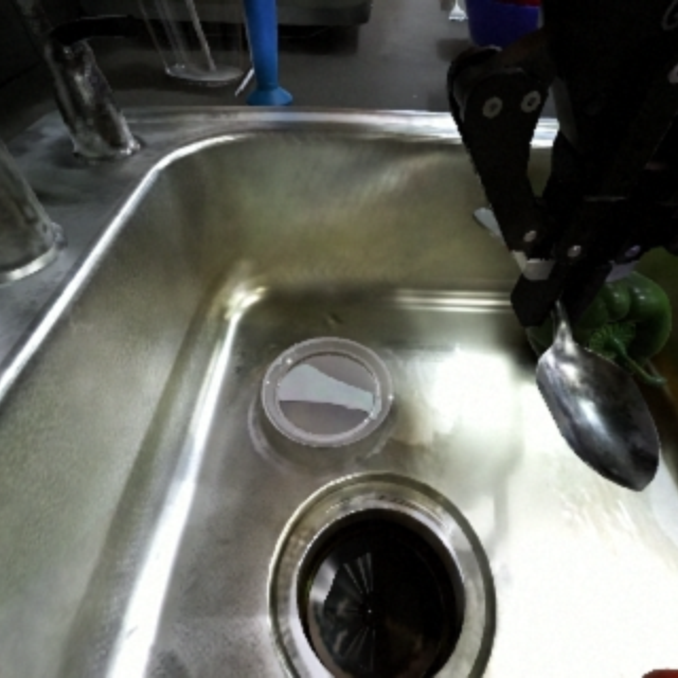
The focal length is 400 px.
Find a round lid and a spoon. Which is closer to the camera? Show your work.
Round lid: pixel (299, 424), depth ≈ 26.3 cm
Spoon: pixel (577, 399), depth ≈ 15.9 cm
Depths: 15.9 < 26.3
Closer: spoon
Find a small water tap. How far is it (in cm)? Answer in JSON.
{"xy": [98, 115], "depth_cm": 21.6}
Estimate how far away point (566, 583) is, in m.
0.211
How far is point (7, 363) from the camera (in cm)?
13.7
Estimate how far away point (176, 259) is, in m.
0.250
